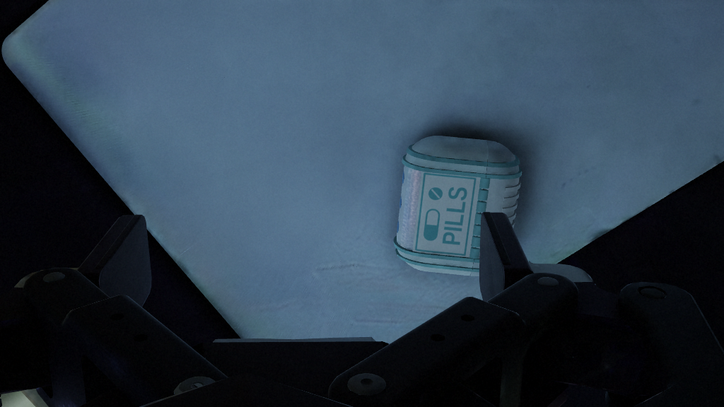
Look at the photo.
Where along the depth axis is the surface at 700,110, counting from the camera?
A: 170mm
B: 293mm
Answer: B
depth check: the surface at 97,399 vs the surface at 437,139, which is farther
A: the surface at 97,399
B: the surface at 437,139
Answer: B
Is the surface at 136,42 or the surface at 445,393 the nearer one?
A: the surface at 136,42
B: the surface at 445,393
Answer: B
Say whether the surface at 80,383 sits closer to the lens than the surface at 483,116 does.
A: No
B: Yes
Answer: B
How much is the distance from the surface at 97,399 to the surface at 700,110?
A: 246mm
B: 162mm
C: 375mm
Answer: A
